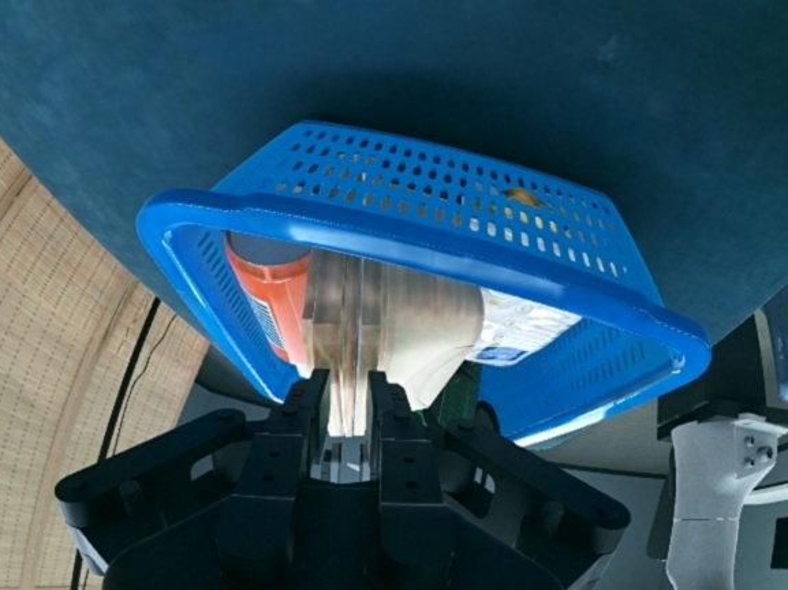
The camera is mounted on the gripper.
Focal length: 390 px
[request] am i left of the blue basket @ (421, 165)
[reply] Yes.
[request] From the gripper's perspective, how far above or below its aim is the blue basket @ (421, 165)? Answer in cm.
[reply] Up by 9.5 cm.
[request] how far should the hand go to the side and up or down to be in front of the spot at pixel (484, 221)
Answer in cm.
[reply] Right by 5.5 cm, then up by 6.9 cm.
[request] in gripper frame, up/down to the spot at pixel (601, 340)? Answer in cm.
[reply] Up by 0.7 cm.
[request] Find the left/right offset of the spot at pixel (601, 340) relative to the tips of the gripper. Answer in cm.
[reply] Right by 14.9 cm.
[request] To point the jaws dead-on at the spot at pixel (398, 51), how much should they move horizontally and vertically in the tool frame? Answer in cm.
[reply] Right by 2.2 cm, then up by 15.1 cm.
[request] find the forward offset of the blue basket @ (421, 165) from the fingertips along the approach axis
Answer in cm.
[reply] 4.9 cm.
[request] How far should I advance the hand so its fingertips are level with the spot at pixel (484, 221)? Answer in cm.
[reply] 2.0 cm.
